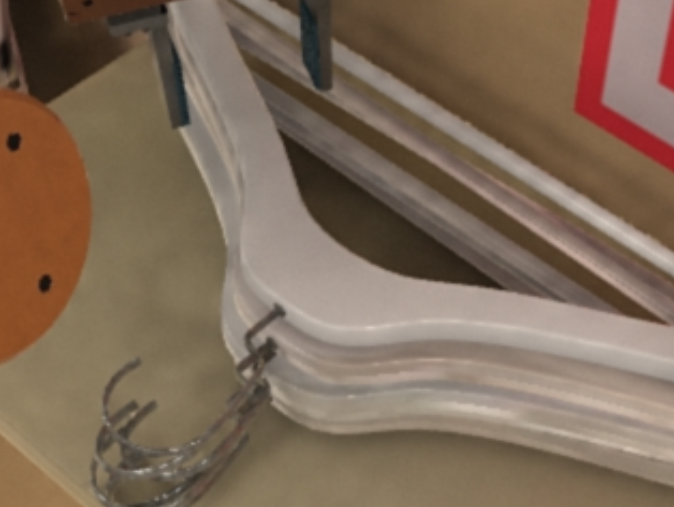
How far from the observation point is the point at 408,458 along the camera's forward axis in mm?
781

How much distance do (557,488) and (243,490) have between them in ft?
0.499

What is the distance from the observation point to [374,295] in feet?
2.359

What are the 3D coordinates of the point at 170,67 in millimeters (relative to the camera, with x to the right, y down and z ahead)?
(-77, -86, 742)

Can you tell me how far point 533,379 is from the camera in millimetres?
709

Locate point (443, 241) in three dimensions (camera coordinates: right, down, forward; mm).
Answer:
(58, -6, 861)

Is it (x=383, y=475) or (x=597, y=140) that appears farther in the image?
(x=597, y=140)

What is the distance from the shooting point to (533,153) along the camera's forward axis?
91.3 cm

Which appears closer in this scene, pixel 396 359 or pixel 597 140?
pixel 396 359

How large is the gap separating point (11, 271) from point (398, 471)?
0.440 m

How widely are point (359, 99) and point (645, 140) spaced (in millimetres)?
152

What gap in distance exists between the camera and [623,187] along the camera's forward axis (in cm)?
87.1

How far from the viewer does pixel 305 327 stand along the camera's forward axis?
719 mm

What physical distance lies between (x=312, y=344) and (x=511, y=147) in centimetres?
25.4

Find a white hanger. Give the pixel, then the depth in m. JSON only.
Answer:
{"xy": [275, 215], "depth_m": 0.753}

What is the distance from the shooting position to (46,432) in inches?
31.35

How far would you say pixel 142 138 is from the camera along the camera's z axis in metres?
0.934
